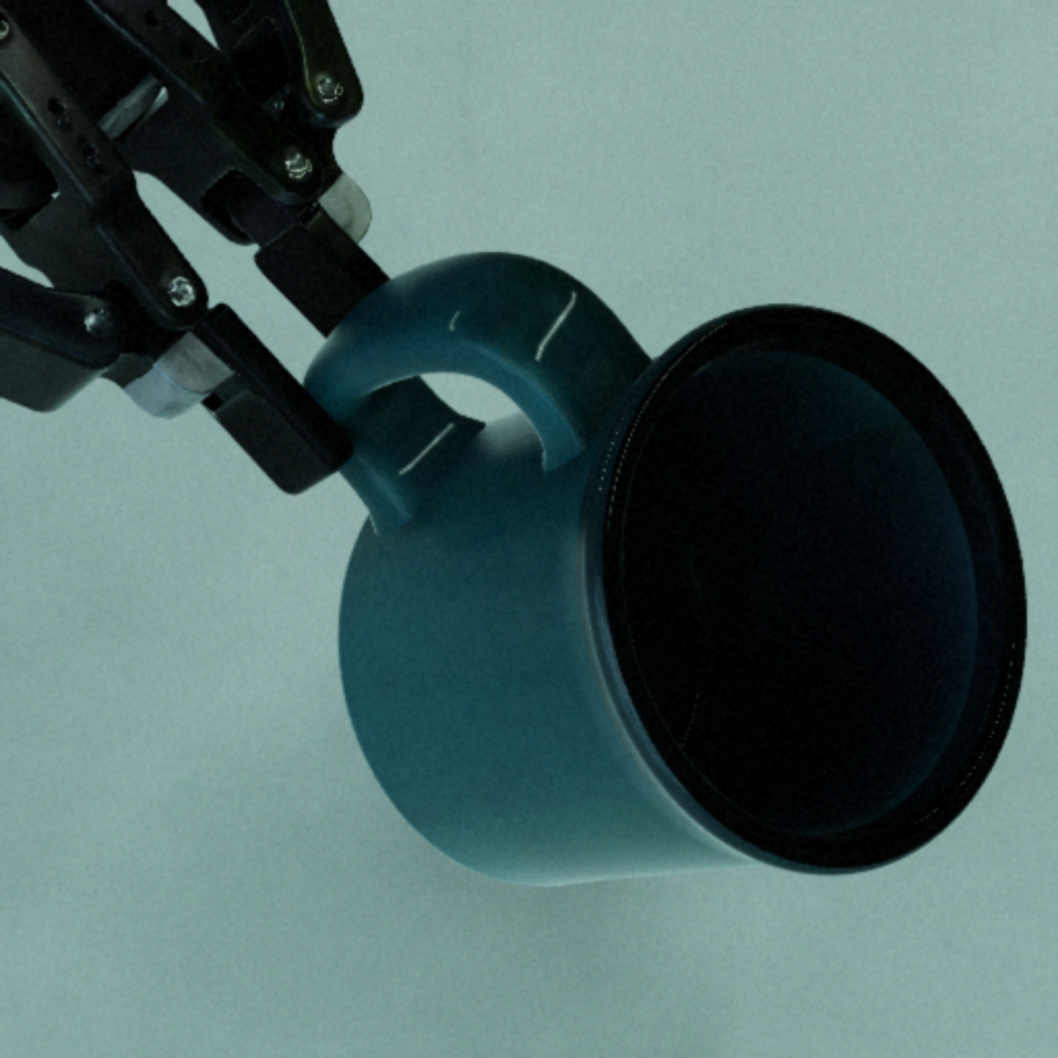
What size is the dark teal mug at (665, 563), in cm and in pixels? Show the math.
Physical span ≈ 12.9 cm
Edge pixels: (345, 575), (1020, 550)
Span in the image = √((1020 − 345)² + (575 − 550)²) = 675 px
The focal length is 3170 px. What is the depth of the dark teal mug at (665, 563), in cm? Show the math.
Depth = focal length × physical span / span in the image = 3170 × 12.9 / 675 = 60.6 cm
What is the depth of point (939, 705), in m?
0.603
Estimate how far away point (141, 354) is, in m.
0.585
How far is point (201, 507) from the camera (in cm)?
74.7
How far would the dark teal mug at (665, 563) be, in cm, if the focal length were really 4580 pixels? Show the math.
Depth = focal length × physical span / span in the image = 4580 × 12.9 / 675 = 87.5 cm
